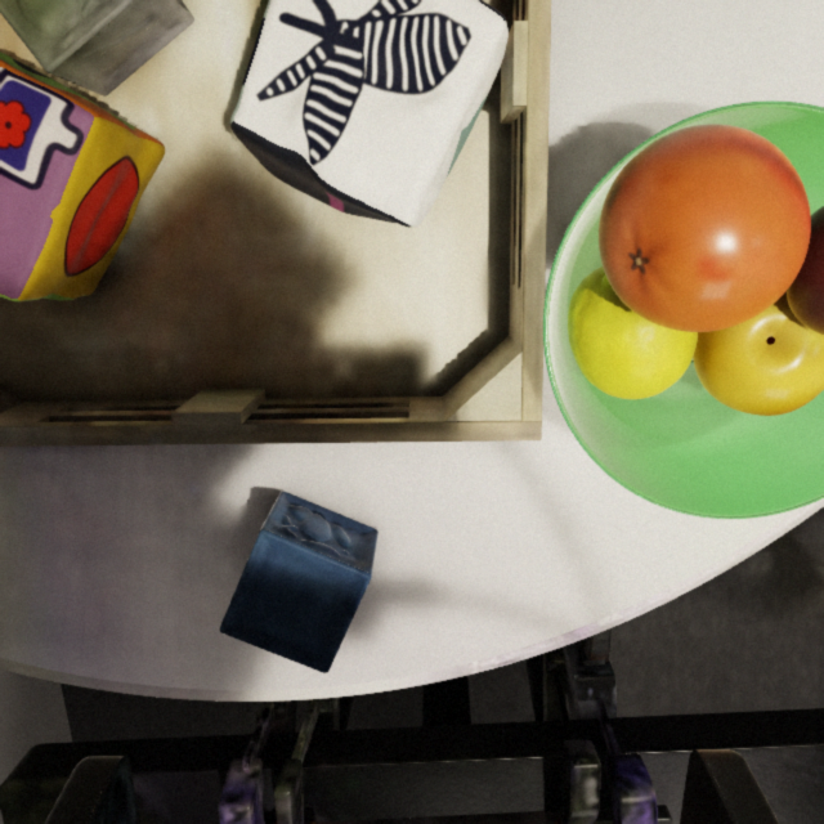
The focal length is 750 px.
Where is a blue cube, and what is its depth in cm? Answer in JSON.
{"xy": [305, 541], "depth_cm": 34.2}
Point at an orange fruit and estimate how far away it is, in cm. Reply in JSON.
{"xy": [737, 225], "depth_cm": 23.8}
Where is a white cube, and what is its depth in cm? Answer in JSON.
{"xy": [357, 95], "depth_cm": 26.0}
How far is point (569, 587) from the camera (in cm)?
39.2
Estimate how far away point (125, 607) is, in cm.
39.9
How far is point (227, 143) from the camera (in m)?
0.34
